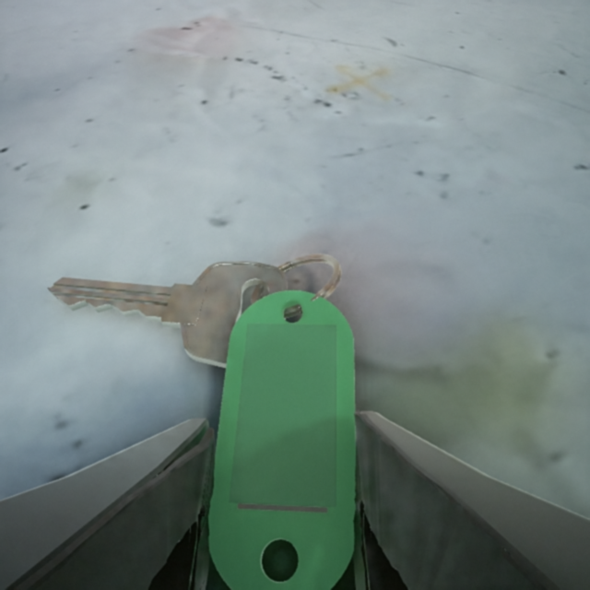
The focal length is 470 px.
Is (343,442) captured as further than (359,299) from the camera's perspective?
No

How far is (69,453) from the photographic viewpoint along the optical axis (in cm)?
7.9

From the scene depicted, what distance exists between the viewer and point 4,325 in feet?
0.312

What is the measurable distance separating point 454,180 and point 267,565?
101 mm

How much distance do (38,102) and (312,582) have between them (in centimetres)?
15.1

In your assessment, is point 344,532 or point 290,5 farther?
point 290,5

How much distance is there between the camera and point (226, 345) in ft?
0.296

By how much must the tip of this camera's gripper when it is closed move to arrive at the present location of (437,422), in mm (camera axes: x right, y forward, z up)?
(27, 12, 3)

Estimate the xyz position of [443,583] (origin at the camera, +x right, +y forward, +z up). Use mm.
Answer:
(9, 29, -18)

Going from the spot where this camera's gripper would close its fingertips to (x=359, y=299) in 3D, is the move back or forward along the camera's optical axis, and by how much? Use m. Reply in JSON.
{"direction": "forward", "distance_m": 0.028}

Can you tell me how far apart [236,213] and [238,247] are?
1.2 centimetres

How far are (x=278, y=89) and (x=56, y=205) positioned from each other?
0.078 m

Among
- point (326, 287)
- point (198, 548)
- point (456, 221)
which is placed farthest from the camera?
point (456, 221)

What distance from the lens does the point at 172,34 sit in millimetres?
176

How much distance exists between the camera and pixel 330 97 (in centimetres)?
15.1

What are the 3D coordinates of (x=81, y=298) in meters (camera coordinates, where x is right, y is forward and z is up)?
(-0.044, 0.097, -0.001)

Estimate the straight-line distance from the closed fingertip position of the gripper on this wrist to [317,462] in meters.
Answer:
0.005

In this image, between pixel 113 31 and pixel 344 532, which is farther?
pixel 113 31

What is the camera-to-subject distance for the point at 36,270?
0.104 meters

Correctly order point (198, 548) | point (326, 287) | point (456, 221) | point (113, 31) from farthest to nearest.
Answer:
point (113, 31)
point (456, 221)
point (326, 287)
point (198, 548)

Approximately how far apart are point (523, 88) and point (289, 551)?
15.6 centimetres

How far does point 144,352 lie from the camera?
0.092 meters

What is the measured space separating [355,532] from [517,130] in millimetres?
125

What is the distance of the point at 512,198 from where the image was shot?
0.122 m

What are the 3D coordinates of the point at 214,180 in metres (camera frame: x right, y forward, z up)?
(-0.021, 0.124, 0.030)

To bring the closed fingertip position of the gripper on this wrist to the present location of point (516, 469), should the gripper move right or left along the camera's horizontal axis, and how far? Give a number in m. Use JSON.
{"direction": "right", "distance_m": 0.039}

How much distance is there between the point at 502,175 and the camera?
12.8 centimetres
